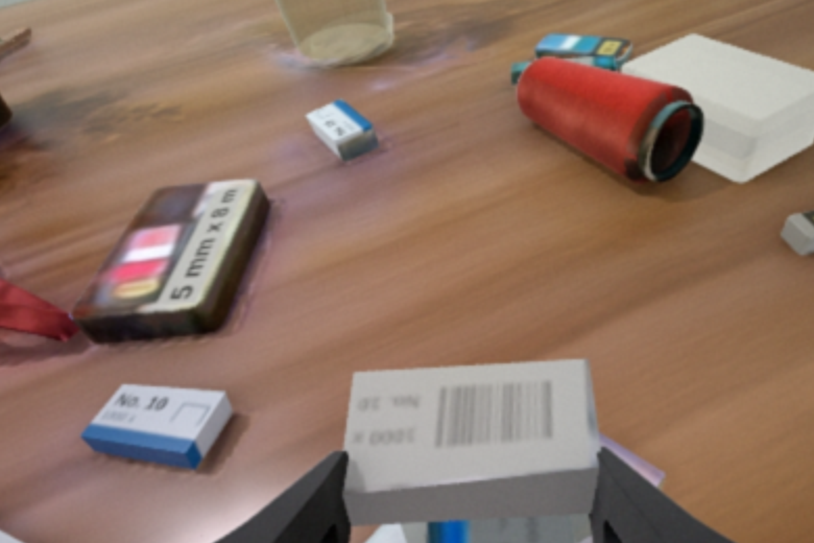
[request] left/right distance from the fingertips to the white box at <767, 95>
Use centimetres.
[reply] 15.5 centimetres to the right, approximately.
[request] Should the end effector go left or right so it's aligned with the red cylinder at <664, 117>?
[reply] Right for the red cylinder at <664, 117>.
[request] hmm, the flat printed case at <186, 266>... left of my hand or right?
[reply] Should be left.
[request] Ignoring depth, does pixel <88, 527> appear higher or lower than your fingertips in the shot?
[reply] In the shot, pixel <88, 527> appears lower than the fingertips.
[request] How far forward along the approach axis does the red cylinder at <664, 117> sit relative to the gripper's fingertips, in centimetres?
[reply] 20.3 centimetres ahead.
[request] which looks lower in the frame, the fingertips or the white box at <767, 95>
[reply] In the frame, the fingertips appear lower than the white box at <767, 95>.
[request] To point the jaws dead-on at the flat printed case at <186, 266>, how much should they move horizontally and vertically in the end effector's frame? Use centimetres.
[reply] Move the gripper 14.7 centimetres to the left and 2.3 centimetres down.
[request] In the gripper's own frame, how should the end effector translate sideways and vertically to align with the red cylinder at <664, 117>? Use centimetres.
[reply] To center the red cylinder at <664, 117> on the tool axis, the gripper moves 9.7 centimetres to the right and 4.6 centimetres up.
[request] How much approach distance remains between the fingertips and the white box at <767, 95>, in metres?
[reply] Still 0.223 metres.
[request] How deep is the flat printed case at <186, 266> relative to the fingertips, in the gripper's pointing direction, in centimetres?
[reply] Around 17.3 centimetres to go.
